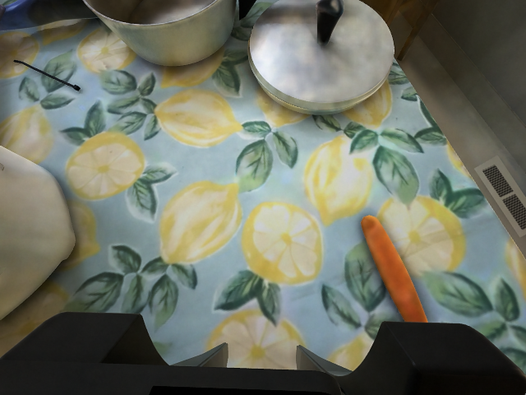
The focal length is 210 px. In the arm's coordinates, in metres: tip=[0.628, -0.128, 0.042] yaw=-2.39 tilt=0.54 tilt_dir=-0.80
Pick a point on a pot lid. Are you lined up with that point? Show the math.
Pot lid: at (355, 48)
Where the gripper would land: (263, 329)
Offset right in the image ≈ 0.088 m
Offset up in the image ≈ 0.265 m
Image right, in the arm's axes = (cos(yaw), sin(yaw)) = (cos(-2.39), sin(-2.39)) = (-0.731, -0.683)
Image up, in the arm's axes = (-sin(yaw), cos(yaw)) = (0.683, -0.731)
Move = offset right · image right + offset up · image up = 0.088 · (-0.731, -0.683) + 0.265 · (0.683, -0.731) = (0.117, -0.254) m
New position = tip + move = (0.628, -0.128) + (0.117, -0.254) = (0.745, -0.382) m
Length of the move = √(0.117² + (-0.254)²) = 0.280 m
Lined up (within 0.02 m)? 0.280 ≥ 0.02, so no
